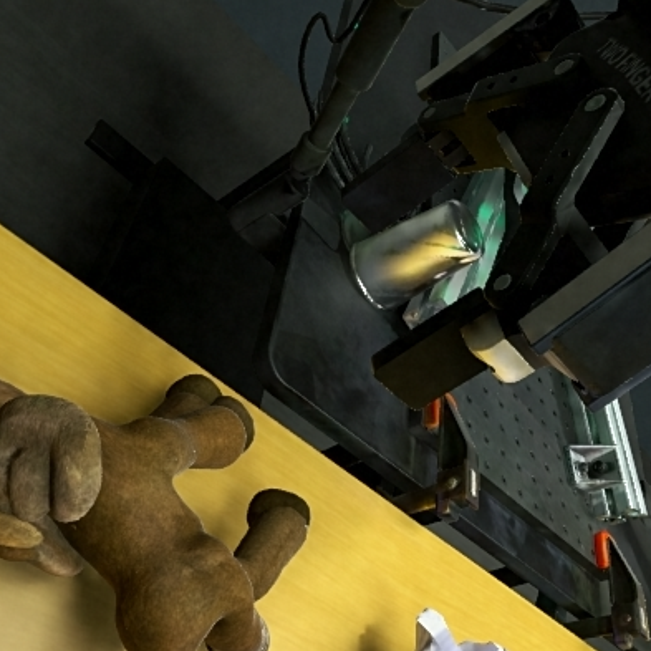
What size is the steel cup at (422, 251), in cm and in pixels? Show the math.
True span ≈ 10.4 cm
Edge pixels: (358, 284), (478, 224)
Span in the image = √((478 − 358)² + (284 − 224)²) = 134 px
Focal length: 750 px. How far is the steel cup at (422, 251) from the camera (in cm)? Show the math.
Distance = focal length × true span / span in the image = 750 × 10.4 / 134 = 58.2 cm
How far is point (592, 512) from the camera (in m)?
0.740
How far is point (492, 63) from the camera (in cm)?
27.2
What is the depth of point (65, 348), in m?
0.370
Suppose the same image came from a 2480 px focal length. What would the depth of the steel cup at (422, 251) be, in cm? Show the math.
Distance = focal length × true span / span in the image = 2480 × 10.4 / 134 = 192.5 cm
